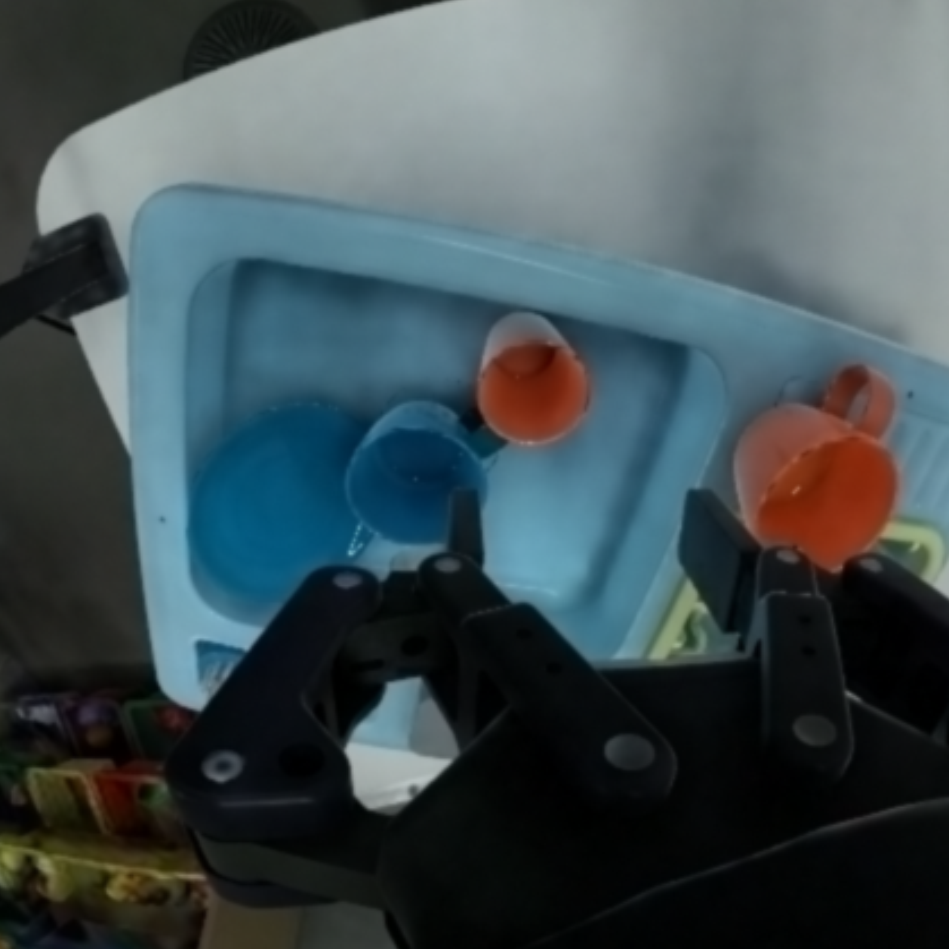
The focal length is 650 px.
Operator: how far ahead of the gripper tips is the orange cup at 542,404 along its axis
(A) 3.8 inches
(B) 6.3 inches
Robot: A
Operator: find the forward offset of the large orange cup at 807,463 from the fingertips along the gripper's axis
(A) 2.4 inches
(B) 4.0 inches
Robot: A
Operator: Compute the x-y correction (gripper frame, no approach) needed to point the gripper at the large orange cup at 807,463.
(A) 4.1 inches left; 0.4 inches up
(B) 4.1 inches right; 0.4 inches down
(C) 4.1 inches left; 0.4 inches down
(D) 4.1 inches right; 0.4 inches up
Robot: B
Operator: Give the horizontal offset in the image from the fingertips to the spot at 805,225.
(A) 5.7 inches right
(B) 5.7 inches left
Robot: A
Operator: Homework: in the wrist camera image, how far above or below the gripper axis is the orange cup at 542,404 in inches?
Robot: 0.1 inches up.
